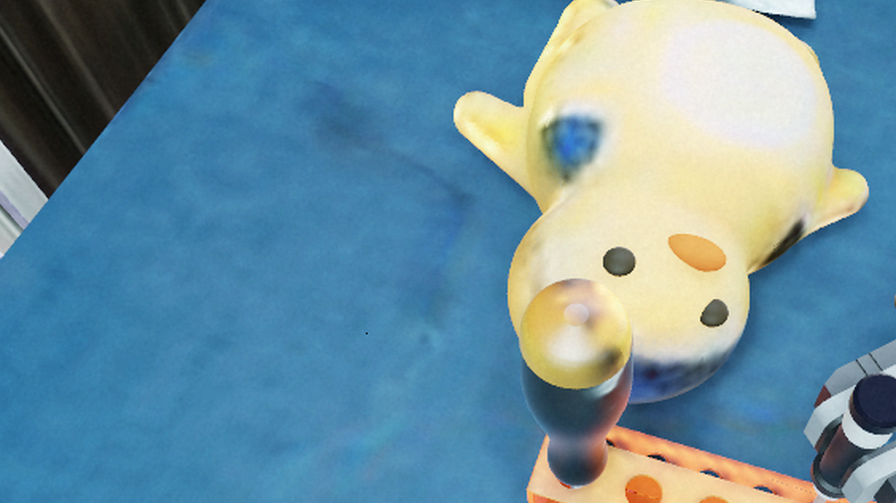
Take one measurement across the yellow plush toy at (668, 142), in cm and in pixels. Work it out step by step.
Physical size: about 17.4 cm
Edge pixels: (512, 321), (775, 22)
Apparent size = sqrt((775 - 512)^2 + (321 - 22)^2) = 398 px
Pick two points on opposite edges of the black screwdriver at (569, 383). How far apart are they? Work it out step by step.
Physical size: about 2.8 cm
Edge pixels: (522, 383), (631, 383)
Apparent size = 631 - 522 = 109 px
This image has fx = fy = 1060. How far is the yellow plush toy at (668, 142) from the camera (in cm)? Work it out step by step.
Distance from the camera = focal length * physical size / apparent size = 1060 * 17.4 / 398 = 46.3 cm
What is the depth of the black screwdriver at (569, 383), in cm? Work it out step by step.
Distance from the camera = focal length * physical size / apparent size = 1060 * 2.8 / 109 = 27.2 cm
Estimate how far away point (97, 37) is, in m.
0.696
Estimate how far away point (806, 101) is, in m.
0.445
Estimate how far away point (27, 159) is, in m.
0.670
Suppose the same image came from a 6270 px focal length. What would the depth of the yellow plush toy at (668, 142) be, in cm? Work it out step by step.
Distance from the camera = focal length * physical size / apparent size = 6270 * 17.4 / 398 = 274.1 cm
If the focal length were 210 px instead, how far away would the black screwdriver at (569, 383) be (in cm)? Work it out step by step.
Distance from the camera = focal length * physical size / apparent size = 210 * 2.8 / 109 = 5.4 cm
